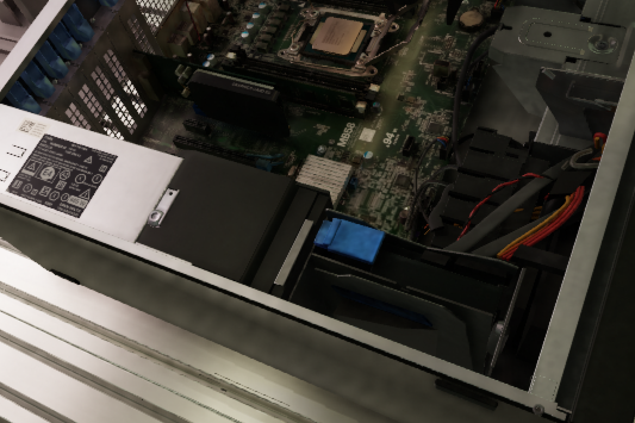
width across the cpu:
0.051 metres.
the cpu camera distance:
0.594 metres.
